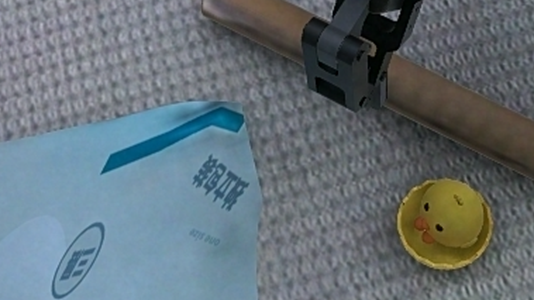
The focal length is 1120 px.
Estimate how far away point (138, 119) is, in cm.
63.5
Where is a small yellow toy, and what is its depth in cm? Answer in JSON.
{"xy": [457, 213], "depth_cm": 55.2}
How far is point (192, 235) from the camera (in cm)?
60.1
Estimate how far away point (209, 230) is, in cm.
60.2
